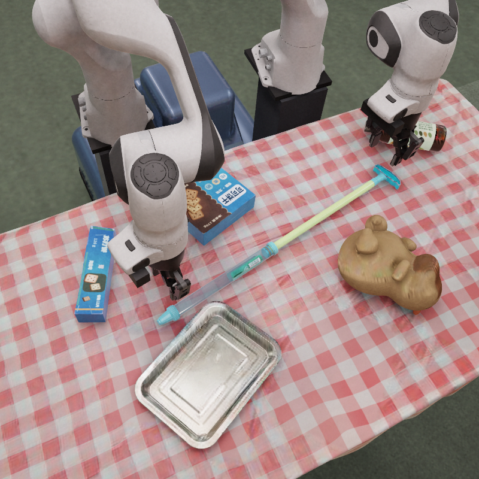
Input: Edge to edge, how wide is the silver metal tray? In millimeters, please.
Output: 259
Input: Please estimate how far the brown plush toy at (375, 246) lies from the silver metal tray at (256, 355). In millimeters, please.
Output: 317
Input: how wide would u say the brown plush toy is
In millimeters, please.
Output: 137
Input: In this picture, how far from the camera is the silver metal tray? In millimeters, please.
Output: 1106
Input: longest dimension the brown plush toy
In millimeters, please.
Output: 213
